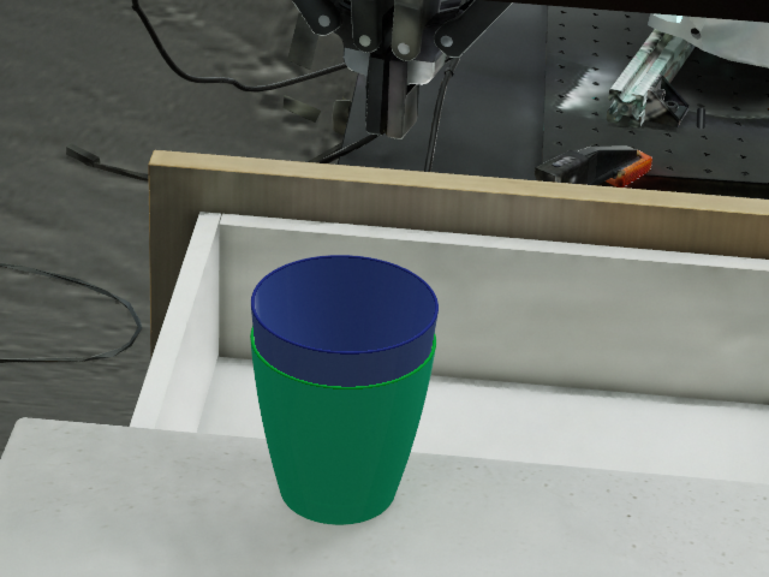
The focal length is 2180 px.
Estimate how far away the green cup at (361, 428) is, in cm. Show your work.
Physical size ≈ 6.4 cm
Opposite edges: (263, 424), (416, 431)
Size in pixels = √((416 - 263)² + (431 - 424)²) = 153 px
Distance = focal length × physical size / size in pixels = 2180 × 6.4 / 153 = 91.2 cm
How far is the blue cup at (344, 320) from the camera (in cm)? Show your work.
Physical size ≈ 7.5 cm
Opposite edges: (252, 320), (437, 320)
Size in pixels = 437 - 252 = 185 px
Distance = focal length × physical size / size in pixels = 2180 × 7.5 / 185 = 88.4 cm
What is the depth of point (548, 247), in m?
1.28
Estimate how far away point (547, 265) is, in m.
1.28
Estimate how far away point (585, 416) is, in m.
1.29
